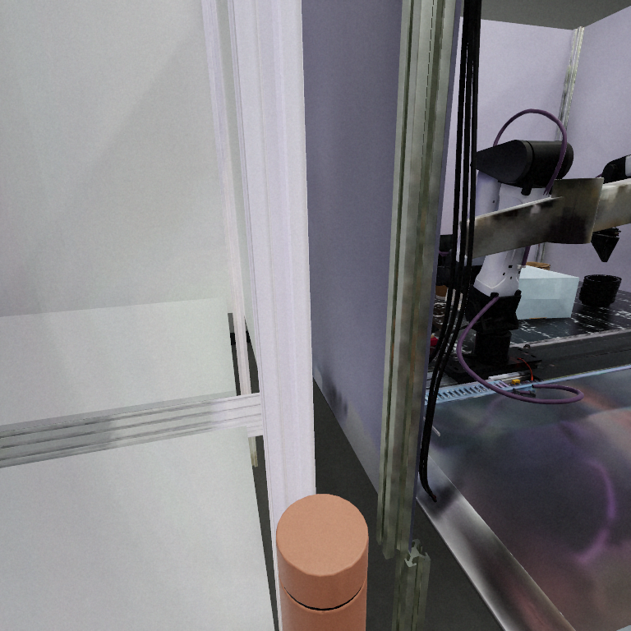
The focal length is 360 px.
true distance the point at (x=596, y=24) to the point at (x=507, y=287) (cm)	140
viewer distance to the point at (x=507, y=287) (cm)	66
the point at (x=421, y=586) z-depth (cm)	44
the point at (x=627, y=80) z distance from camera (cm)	125
